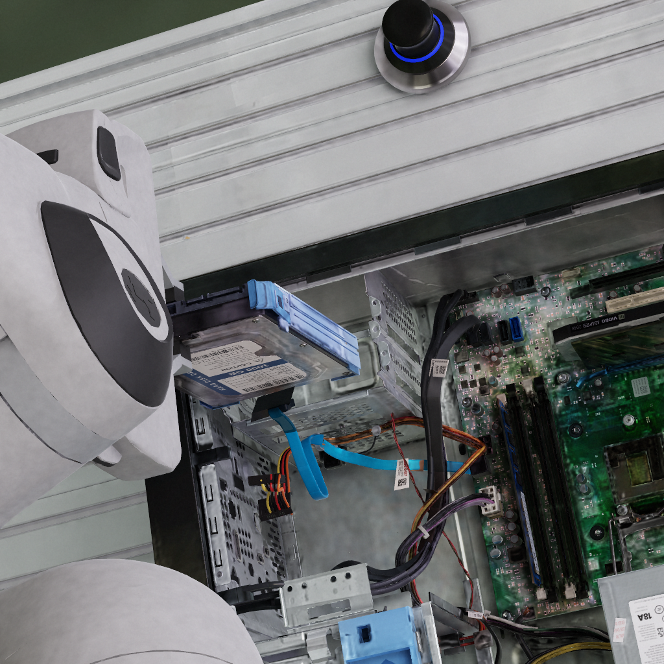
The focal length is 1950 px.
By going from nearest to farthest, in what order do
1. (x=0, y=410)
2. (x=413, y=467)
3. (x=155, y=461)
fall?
(x=0, y=410)
(x=155, y=461)
(x=413, y=467)

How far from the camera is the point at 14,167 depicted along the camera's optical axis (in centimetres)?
92.5

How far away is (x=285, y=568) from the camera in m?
1.434

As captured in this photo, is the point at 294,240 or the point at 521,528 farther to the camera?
the point at 294,240

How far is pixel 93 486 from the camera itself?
1.503 meters

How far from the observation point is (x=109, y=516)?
149.3 centimetres

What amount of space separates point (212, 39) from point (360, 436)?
40.4cm

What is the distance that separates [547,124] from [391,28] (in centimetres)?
13.8

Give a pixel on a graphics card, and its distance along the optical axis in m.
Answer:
[623,329], 1.319 m

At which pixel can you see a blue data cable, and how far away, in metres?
(318, 490), 1.280 metres

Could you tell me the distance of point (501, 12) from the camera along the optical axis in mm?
1509

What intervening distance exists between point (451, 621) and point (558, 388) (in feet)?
0.650

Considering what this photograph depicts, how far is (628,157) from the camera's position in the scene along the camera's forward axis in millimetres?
1459

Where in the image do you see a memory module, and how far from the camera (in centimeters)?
[517,486], 136.1 centimeters

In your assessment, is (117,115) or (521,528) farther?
(117,115)

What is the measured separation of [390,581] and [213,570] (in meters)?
0.128

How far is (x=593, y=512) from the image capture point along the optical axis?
4.479ft

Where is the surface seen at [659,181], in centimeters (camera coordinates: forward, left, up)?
(125.3, -21.0, 9.6)

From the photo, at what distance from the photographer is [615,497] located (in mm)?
1359

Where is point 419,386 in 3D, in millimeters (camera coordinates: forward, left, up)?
(1443, -65, -40)
